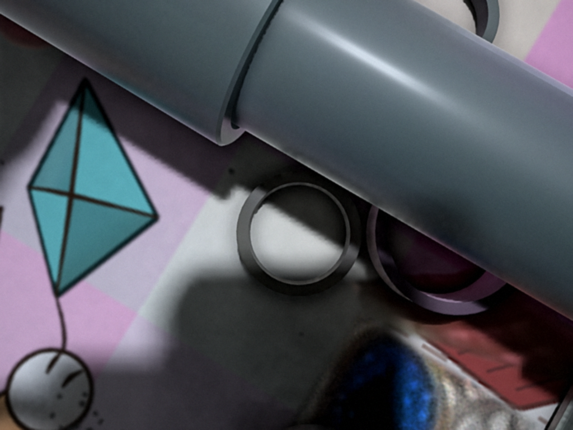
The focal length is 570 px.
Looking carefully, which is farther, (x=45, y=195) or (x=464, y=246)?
(x=45, y=195)

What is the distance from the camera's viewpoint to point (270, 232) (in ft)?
0.339

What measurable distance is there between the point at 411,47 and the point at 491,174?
0.058ft

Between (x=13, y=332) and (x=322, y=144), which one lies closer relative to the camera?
(x=322, y=144)

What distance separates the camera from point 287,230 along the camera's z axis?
103 millimetres

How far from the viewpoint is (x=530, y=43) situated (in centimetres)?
10.4

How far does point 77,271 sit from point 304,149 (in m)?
0.052

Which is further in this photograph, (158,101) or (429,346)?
(429,346)

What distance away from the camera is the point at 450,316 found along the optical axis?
0.340 ft

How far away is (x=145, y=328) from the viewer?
0.338 ft

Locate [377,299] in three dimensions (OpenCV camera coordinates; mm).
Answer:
(16, 15, 103)

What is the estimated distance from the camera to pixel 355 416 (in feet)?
0.339

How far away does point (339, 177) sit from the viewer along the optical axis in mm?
77

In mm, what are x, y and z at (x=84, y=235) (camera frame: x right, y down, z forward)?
(-36, 4, 103)

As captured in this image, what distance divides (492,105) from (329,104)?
0.019 metres

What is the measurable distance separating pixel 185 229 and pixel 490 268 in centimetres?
5.3

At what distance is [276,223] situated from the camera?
103 mm
